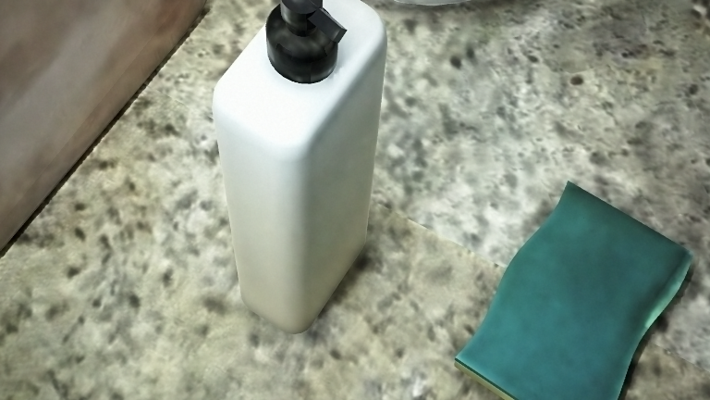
What distance is the soap bottle seen at (286, 234) from the camera at, in millimetres? Return JSON. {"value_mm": 387}
How far away does the spot at pixel (42, 94) sit from the point where this was shot, in millimetres? Return JSON. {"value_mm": 471}
Relative to the camera, is the spot at pixel (361, 81) nearer than the spot at pixel (606, 33)? Return JSON. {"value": true}
How far away from the viewer does the spot at pixel (440, 144) sit, in millimetres? Return JSON. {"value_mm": 535}
Depth reading at the spot at pixel (129, 33), in millimetres? Return JSON. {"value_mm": 510}
